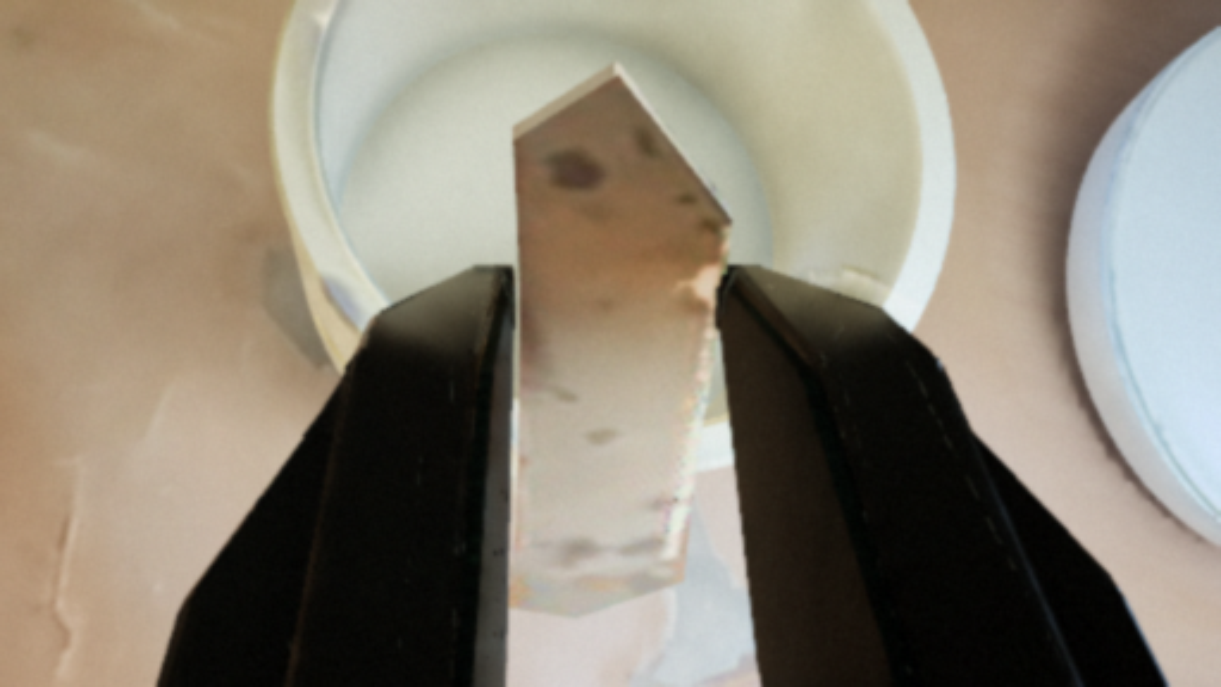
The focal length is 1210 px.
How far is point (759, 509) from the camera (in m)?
0.09
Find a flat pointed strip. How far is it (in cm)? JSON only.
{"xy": [628, 282], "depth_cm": 9.9}
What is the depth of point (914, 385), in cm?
6.9
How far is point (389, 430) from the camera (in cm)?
6.5
